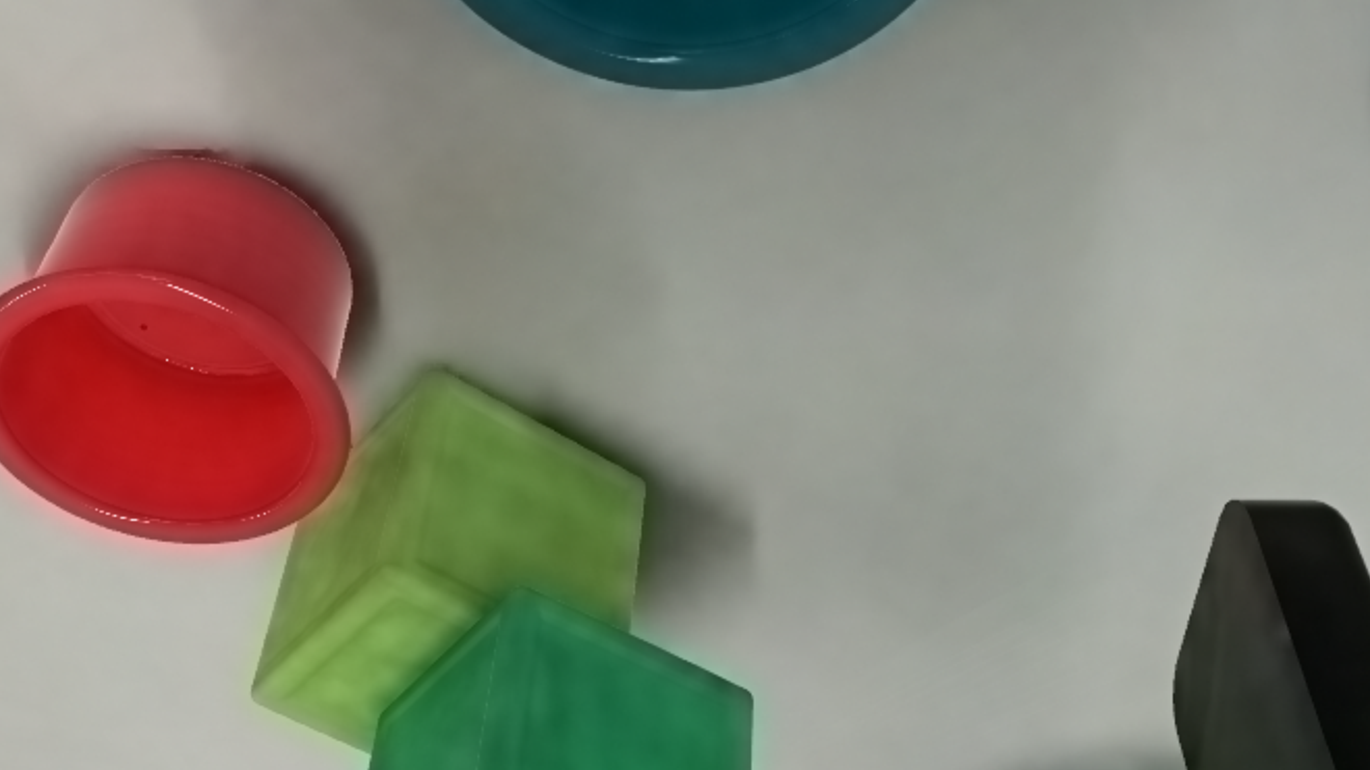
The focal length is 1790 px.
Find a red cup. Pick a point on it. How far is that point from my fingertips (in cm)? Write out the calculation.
Where the fingertips would meet: at (557, 443), depth ~ 12.8 cm
Red cup: at (154, 333), depth ~ 35.6 cm
Ahead = object depth - fingertip depth = 35.6 - 12.8 = 22.8 cm
Right of the fingertips ~ -9.1 cm
Down from the fingertips ~ -0.5 cm
Total distance = sqrt(ahead**2 + right**2 + down**2) = sqrt(22.8**2 + (-9.1)**2 + (-0.5)**2) = 24.6 cm
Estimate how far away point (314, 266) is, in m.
0.328
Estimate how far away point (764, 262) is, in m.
0.341
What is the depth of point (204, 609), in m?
0.426
